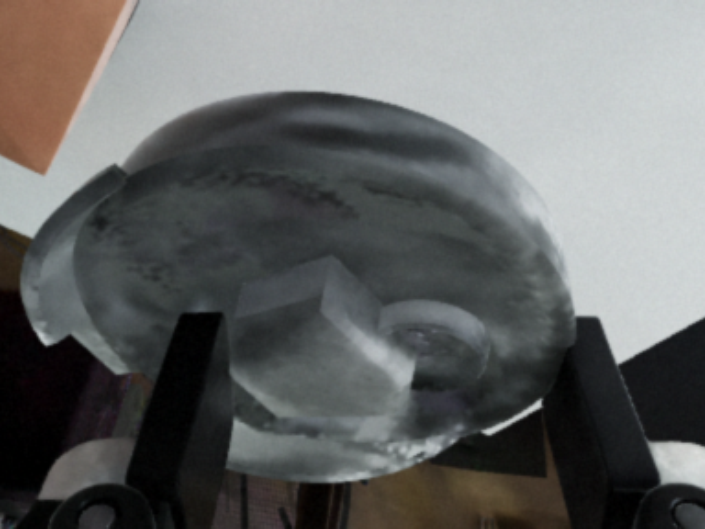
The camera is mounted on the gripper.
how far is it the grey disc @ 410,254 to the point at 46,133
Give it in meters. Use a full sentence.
The vector from the grey disc @ 410,254 to the point at 46,133 has a length of 0.259 meters.
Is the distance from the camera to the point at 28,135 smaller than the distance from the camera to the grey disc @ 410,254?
nope
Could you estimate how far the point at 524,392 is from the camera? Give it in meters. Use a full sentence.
Along the camera's viewing axis, the point at 524,392 is 0.135 meters out.
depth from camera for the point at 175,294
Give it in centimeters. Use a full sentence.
The estimated depth of the point at 175,294 from the camera is 13.7 centimeters.
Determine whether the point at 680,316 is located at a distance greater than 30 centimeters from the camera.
yep
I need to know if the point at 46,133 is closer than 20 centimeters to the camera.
nope
